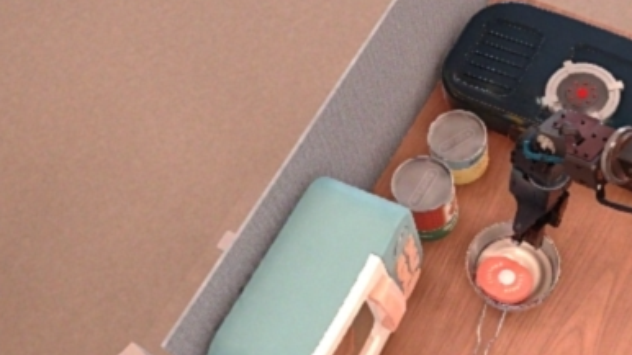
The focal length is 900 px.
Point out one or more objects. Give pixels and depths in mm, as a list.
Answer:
- tomato sauce can (416, 177): 949 mm
- microwave (365, 252): 836 mm

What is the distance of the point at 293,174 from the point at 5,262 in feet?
4.155

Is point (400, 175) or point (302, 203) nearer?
point (302, 203)

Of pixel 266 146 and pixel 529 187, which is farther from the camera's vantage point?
pixel 266 146

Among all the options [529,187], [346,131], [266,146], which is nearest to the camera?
[529,187]

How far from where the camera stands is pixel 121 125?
6.732 feet

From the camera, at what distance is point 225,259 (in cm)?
81.3

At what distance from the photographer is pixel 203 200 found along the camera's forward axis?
1.918 meters

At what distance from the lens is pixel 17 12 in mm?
2274

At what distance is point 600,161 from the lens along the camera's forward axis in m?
0.724

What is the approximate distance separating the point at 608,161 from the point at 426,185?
25.4 centimetres

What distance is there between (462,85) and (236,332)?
0.397 m

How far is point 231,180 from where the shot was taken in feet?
6.320

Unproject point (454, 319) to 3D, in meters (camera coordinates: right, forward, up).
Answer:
(0.147, 0.945, -0.152)

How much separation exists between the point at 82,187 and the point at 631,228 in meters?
1.345

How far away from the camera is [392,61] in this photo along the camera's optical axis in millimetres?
956

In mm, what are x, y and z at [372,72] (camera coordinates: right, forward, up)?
(59, 924, 108)

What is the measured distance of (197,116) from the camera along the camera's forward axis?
2020mm
